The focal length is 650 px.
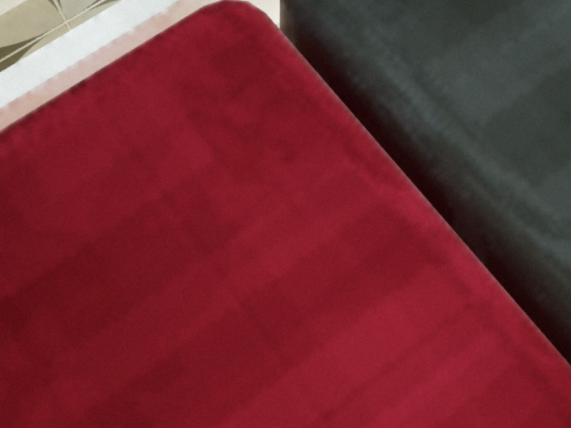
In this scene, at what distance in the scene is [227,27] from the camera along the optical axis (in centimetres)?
25.9

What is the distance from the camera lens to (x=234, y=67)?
25.4 centimetres

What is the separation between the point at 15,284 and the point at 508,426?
172 mm

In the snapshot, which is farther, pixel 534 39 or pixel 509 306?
pixel 534 39

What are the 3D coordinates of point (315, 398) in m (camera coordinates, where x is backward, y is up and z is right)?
(-0.216, -0.060, 0.010)

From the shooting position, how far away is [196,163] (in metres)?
0.241

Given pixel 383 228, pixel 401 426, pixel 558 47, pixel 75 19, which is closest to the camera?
pixel 401 426

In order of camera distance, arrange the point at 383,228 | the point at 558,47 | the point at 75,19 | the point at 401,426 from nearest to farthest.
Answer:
the point at 401,426
the point at 383,228
the point at 558,47
the point at 75,19

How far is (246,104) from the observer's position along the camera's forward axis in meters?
0.249

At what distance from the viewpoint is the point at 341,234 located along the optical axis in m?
0.233

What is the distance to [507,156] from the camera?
9.59 inches

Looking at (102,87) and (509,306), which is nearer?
(509,306)

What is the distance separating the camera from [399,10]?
262 mm

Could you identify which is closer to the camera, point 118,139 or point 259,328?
point 259,328

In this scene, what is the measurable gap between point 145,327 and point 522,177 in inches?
5.71

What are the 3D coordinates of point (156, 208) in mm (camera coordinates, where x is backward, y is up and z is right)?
(-235, 2, -47)

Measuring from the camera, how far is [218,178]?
0.239 metres

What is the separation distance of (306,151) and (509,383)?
0.345 ft

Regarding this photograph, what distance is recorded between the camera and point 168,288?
22.7 centimetres

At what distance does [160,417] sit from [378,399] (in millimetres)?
71

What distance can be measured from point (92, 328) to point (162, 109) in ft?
0.281

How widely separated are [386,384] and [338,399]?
0.017m

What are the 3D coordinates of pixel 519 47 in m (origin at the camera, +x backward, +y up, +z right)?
(-0.258, 0.065, 0.092)
